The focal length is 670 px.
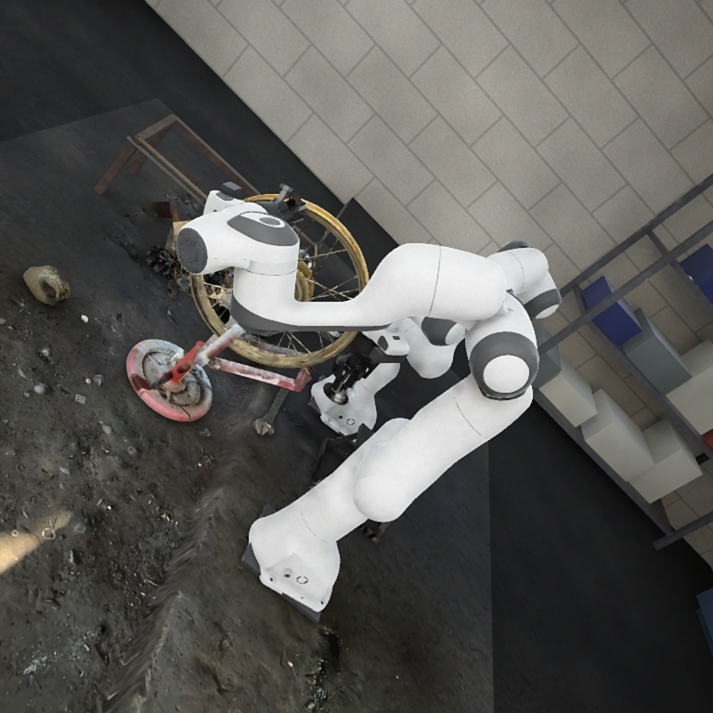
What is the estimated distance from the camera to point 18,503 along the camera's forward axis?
3.641 feet

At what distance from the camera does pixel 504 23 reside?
278.5 cm

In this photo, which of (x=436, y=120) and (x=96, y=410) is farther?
(x=436, y=120)

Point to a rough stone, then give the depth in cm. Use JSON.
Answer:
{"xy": [48, 290], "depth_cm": 139.5}

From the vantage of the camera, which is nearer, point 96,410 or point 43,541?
point 43,541

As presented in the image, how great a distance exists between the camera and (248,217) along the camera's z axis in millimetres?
1011

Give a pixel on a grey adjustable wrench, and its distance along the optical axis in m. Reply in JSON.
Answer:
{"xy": [265, 425], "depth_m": 1.601}

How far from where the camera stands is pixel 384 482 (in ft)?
3.69

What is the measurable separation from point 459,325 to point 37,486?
0.87 m

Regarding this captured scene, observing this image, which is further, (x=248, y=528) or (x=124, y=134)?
(x=124, y=134)

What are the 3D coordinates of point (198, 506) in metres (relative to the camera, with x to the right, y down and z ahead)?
(-0.326, 0.308, 1.386)

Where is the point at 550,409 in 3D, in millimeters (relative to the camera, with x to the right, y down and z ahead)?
(884, 243, 3061)

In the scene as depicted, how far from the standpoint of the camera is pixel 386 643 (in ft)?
4.81

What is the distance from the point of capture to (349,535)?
1.60 m

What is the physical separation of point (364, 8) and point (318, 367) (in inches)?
68.21

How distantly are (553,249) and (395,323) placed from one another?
77.32 inches

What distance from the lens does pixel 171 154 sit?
7.409 ft

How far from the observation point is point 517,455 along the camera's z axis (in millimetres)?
2720

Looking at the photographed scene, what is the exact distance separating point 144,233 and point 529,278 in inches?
40.95
